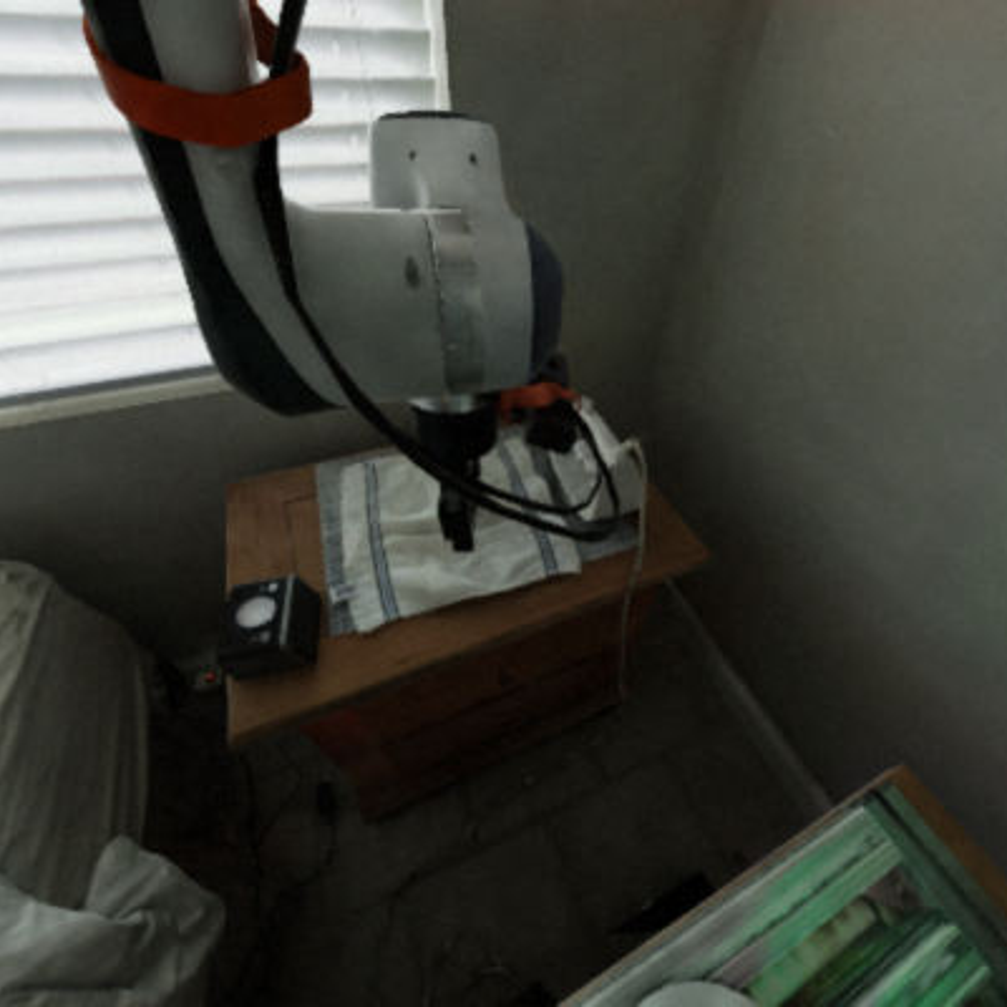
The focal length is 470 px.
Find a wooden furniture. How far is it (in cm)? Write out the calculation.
Location: (499, 708)
Edges: (390, 762), (601, 668)
Size in the image = sqrt((601 - 390)**2 + (762 - 668)**2) = 231 px
Real size ~ 42.4 cm
Distance from the camera = focal length * real size / size in the image = 470 * 42.4 / 231 = 86.3 cm
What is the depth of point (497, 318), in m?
0.228
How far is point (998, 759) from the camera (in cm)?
66.1
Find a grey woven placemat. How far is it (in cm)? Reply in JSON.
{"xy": [333, 529], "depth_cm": 69.6}
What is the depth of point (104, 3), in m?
0.115
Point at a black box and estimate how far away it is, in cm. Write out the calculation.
Location: (258, 645)
Edges: (261, 581), (276, 674)
Size in the image = sqrt((276 - 261)**2 + (674 - 581)**2) = 94 px
Real size ~ 10.7 cm
Distance from the camera = focal length * real size / size in the image = 470 * 10.7 / 94 = 53.5 cm
